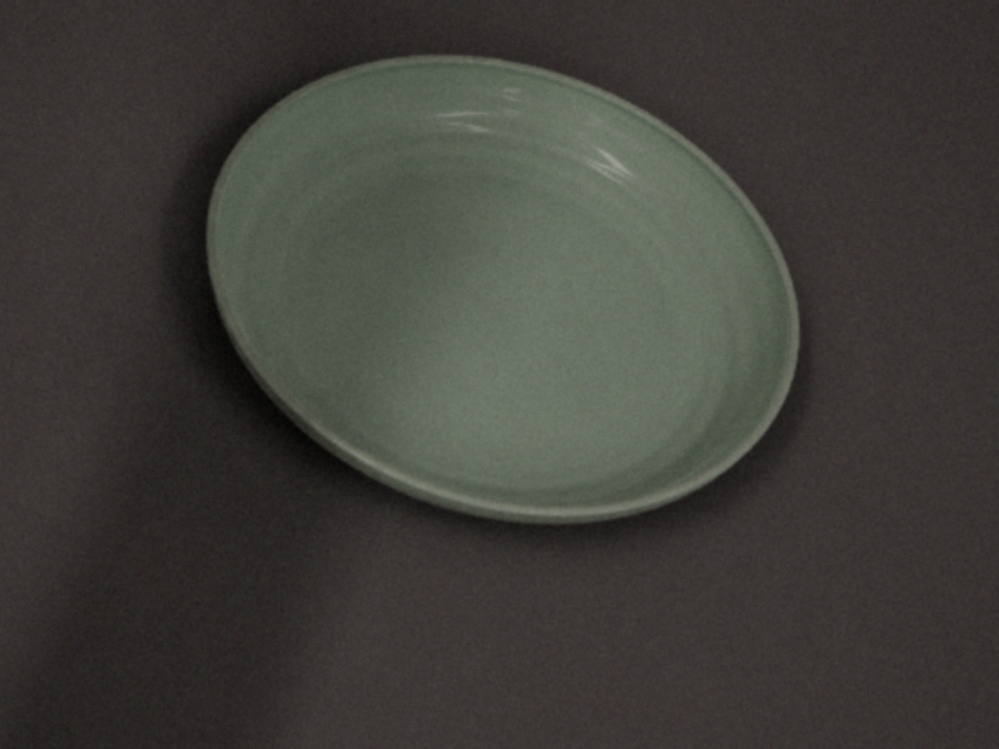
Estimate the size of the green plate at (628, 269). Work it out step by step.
Actual size ≈ 20.0 cm
Edge pixels: (211, 194), (788, 386)
Size in pixels = √((788 - 211)² + (386 - 194)²) = 608 px
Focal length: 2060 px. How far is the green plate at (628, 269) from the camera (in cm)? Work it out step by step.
Distance from the camera = focal length × actual size / size in pixels = 2060 × 20.0 / 608 = 67.8 cm
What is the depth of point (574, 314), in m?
0.698
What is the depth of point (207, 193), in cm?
70.7
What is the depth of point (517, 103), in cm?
73.9
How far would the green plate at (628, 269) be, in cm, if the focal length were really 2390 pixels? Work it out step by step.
Distance from the camera = focal length × actual size / size in pixels = 2390 × 20.0 / 608 = 78.6 cm
